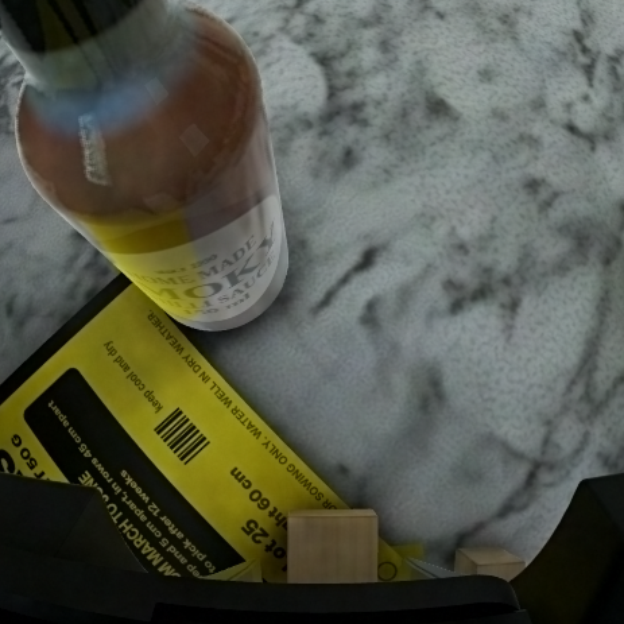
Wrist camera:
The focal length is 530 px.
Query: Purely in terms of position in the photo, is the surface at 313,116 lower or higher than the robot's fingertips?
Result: higher
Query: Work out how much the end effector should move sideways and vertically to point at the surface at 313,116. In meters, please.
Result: left by 0.006 and up by 0.125
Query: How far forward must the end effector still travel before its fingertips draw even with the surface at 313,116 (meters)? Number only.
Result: 0.101
